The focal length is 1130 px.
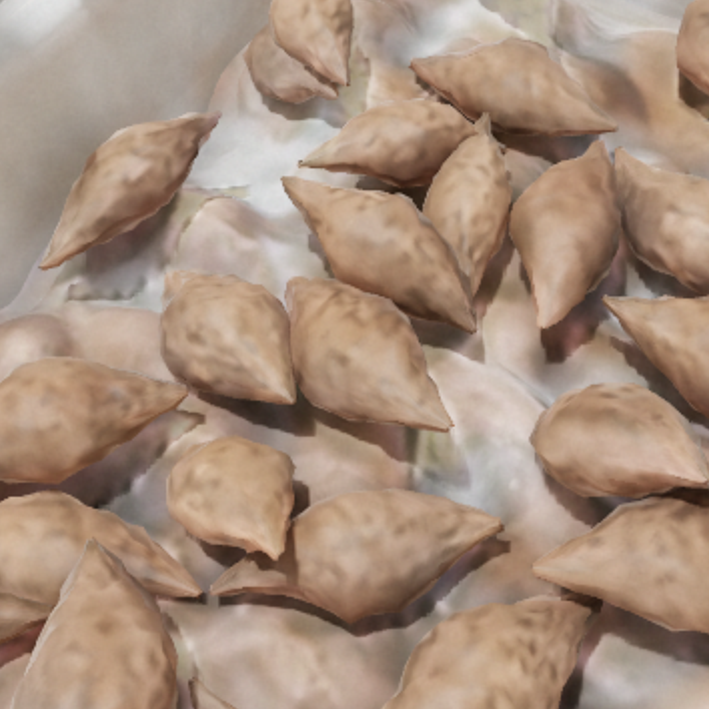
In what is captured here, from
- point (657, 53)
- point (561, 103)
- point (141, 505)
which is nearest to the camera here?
point (141, 505)

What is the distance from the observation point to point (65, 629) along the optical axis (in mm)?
191

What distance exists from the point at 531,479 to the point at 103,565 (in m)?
0.083

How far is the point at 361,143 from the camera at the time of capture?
25.7cm

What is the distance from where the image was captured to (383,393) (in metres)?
0.219

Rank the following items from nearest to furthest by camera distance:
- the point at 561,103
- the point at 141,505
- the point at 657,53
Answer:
the point at 141,505 < the point at 561,103 < the point at 657,53

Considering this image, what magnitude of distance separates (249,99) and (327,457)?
0.116m

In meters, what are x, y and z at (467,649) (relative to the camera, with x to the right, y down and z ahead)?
(0.019, 0.048, 0.193)

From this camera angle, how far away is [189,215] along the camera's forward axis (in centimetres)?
27.4

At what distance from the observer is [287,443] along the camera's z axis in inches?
9.44

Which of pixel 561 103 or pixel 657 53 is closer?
pixel 561 103

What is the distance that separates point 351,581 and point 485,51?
0.458 ft

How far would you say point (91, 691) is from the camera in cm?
18.2

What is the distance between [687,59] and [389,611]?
154mm

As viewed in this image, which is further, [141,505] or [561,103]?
[561,103]

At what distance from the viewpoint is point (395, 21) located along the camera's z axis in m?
0.306

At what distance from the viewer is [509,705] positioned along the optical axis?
19.0cm

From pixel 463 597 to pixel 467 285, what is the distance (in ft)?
0.207

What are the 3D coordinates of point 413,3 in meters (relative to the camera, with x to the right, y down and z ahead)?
(0.017, -0.102, 0.318)

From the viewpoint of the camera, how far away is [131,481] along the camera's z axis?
240 millimetres

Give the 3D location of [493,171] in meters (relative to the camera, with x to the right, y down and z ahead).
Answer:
(0.031, -0.041, 0.251)

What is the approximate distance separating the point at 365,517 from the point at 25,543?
0.066m
